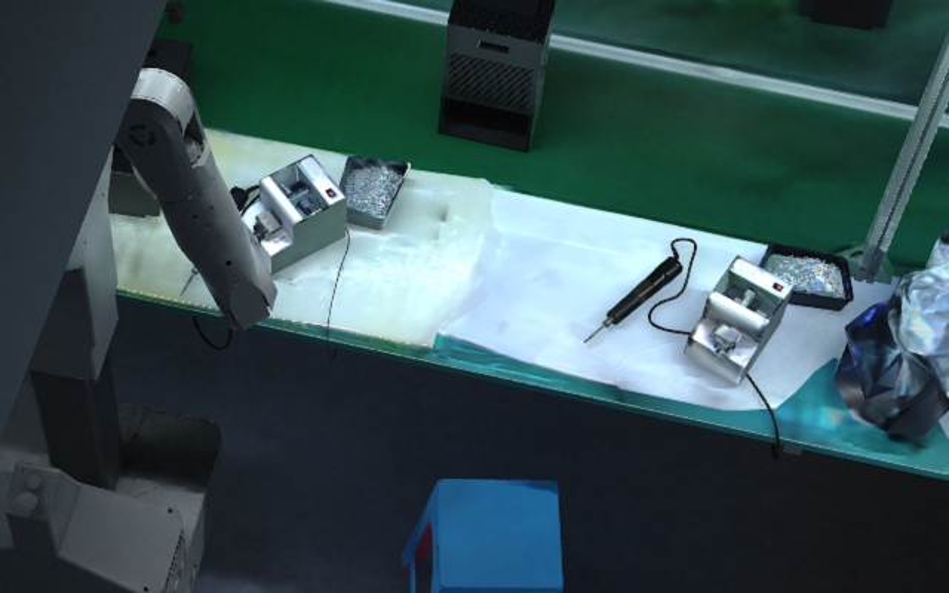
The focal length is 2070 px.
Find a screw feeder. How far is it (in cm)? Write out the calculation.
Pixel: (764, 301)
Opposite edges: (711, 368), (766, 270)
Size in the image = √((766 - 711)² + (368 - 270)²) = 112 px
Actual size ≈ 21.9 cm
Depth = focal length · actual size / size in the image = 2070 · 21.9 / 112 = 404.8 cm
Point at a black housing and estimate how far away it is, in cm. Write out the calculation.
Pixel: (479, 89)
Opposite edges: (443, 62), (543, 77)
Size in the image = √((543 - 443)² + (77 - 62)²) = 101 px
Actual size ≈ 20.5 cm
Depth = focal length · actual size / size in the image = 2070 · 20.5 / 101 = 420.1 cm
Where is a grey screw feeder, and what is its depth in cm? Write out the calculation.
Pixel: (276, 212)
Opposite edges: (273, 173), (315, 253)
Size in the image = √((315 - 273)² + (253 - 173)²) = 90 px
Actual size ≈ 18.2 cm
Depth = focal length · actual size / size in the image = 2070 · 18.2 / 90 = 418.6 cm
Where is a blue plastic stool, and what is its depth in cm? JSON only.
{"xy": [524, 531], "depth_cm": 414.3}
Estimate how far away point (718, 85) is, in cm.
449.3
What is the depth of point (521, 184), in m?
4.308
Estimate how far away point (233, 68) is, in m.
4.426
